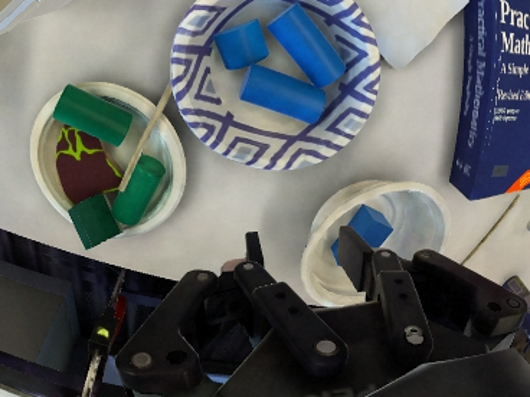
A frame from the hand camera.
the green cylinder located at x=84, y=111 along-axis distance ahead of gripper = 5.7 centimetres
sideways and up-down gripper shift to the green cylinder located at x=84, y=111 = Left: 14.6 centimetres, up: 7.6 centimetres
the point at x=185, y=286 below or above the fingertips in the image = Below
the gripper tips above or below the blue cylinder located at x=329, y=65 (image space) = Below
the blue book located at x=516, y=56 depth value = 16.9 centimetres
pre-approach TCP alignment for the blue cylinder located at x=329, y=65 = Right: 3.1 centimetres, up: 10.7 centimetres
